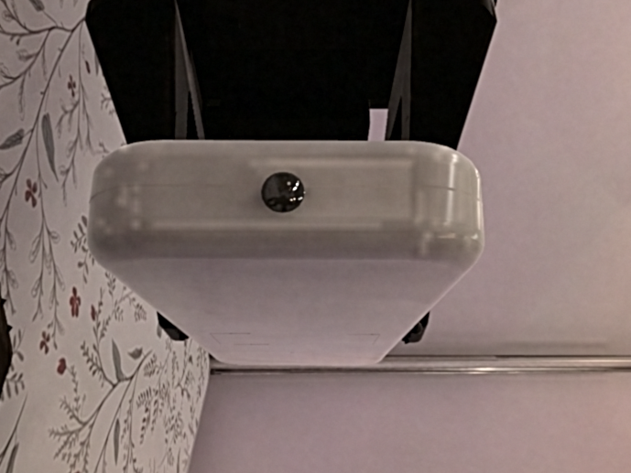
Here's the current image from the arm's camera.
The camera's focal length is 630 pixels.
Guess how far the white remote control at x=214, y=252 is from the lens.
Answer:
approximately 78 mm
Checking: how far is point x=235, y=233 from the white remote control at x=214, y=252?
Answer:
approximately 4 mm
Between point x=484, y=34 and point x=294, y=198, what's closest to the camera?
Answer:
point x=294, y=198
